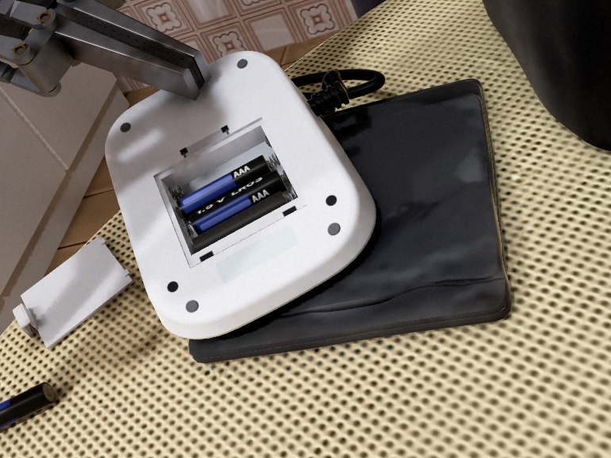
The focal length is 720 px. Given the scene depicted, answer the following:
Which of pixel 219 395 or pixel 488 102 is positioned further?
pixel 488 102

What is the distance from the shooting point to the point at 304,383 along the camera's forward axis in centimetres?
28.1

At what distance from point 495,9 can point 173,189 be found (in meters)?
0.185

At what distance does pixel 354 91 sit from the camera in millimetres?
368

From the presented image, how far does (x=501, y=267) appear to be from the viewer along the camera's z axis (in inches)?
10.57

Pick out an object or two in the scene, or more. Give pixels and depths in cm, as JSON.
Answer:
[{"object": "white battery cover", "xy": [60, 300], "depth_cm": 37.9}, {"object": "white blood pressure monitor", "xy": [164, 172], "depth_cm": 32.4}]

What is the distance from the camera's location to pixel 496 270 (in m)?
0.266

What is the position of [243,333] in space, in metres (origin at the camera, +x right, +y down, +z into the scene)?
(-0.026, 0.043, 0.299)

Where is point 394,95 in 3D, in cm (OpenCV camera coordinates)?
(4.8, -7.2, 39.1)

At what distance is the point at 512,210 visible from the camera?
29.9 centimetres

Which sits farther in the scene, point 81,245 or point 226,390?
point 81,245

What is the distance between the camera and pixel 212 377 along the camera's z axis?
0.995 ft

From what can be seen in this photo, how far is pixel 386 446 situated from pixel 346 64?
25.4cm

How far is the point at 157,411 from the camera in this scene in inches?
11.93

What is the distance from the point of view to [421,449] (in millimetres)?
242

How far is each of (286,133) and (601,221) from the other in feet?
0.441

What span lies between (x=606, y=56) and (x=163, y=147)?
0.620 feet

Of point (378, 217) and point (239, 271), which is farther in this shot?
point (378, 217)
